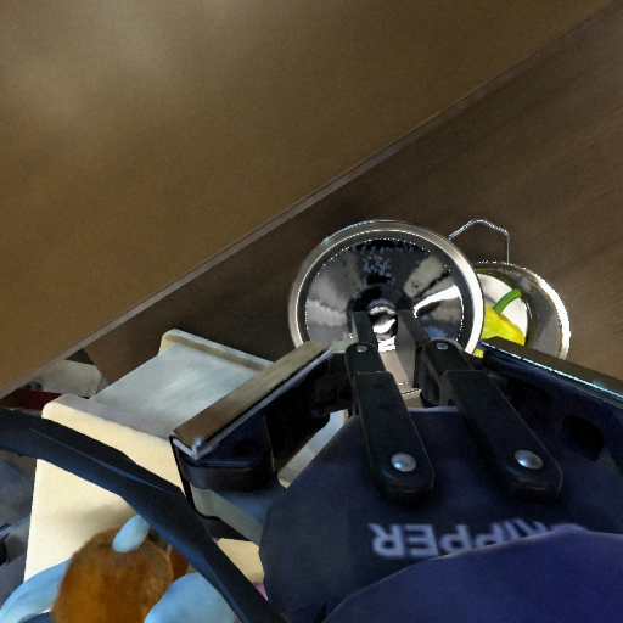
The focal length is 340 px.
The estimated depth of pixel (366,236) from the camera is 0.162 m.
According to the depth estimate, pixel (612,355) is 0.226 m from the camera.
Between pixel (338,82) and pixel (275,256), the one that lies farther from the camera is pixel (275,256).
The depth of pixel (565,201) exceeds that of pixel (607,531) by 0.150 m.
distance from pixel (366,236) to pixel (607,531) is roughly 0.129 m
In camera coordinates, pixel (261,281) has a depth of 0.243 m.
